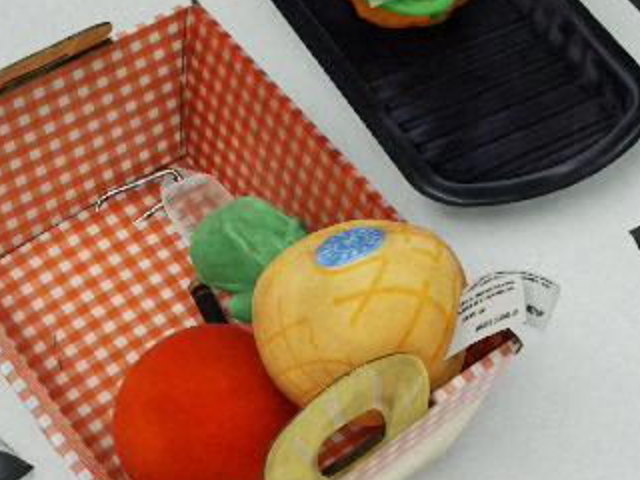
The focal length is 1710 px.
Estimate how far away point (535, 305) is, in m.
0.71
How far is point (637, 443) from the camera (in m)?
0.81
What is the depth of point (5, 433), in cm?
79.2
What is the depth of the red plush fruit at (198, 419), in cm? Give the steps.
Physical span: about 7.4 cm
Opposite edges: (122, 468), (269, 375)
Apparent span = sqrt((269 - 122)^2 + (468 - 375)^2) = 174 px
Distance from the camera = focal length * physical span / apparent span = 1710 * 7.4 / 174 = 72.7 cm
